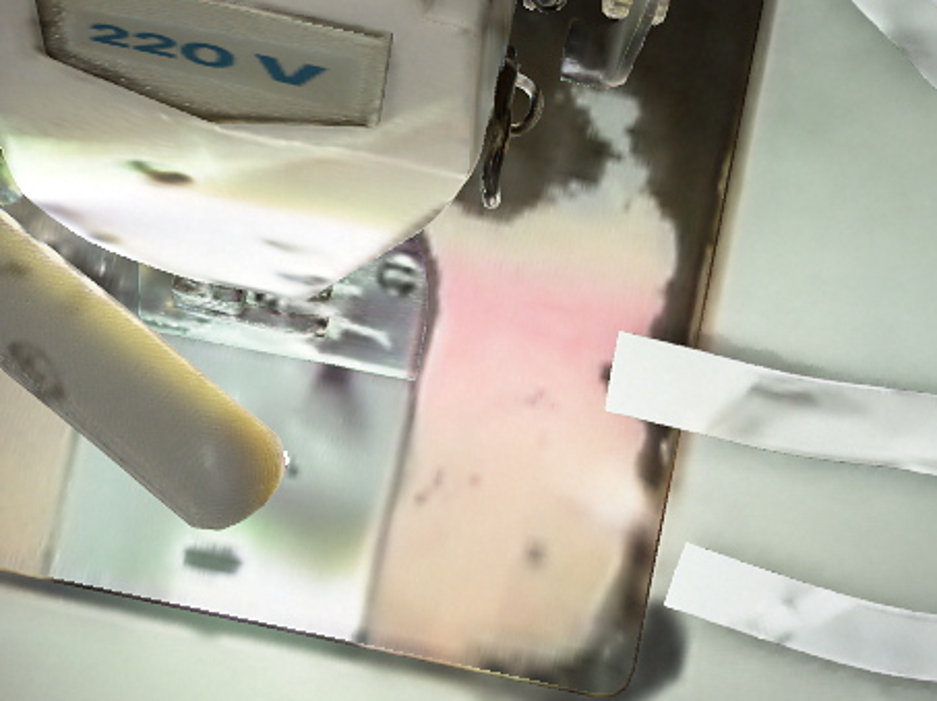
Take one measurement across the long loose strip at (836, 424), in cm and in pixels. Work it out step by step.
Actual size ≈ 1.6 cm
Edge pixels: (829, 460), (845, 382)
Size in pixels = √((845 - 829)² + (460 - 382)²) = 80 px
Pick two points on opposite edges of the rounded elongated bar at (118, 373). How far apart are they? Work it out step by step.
Actual size ≈ 2.1 cm
Edge pixels: (74, 428), (154, 330)
Size in pixels = √((154 - 74)² + (428 - 330)²) = 127 px
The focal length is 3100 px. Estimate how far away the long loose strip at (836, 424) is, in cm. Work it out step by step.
Distance = focal length × actual size / size in pixels = 3100 × 1.6 / 80 = 62.0 cm
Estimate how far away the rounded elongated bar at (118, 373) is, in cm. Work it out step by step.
Distance = focal length × actual size / size in pixels = 3100 × 2.1 / 127 = 51.3 cm
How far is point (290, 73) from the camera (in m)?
0.445
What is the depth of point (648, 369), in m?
0.620
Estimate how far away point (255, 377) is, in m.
0.625
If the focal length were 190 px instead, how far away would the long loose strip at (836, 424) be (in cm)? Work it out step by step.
Distance = focal length × actual size / size in pixels = 190 × 1.6 / 80 = 3.8 cm
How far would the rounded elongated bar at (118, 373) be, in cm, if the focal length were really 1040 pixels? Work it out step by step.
Distance = focal length × actual size / size in pixels = 1040 × 2.1 / 127 = 17.2 cm
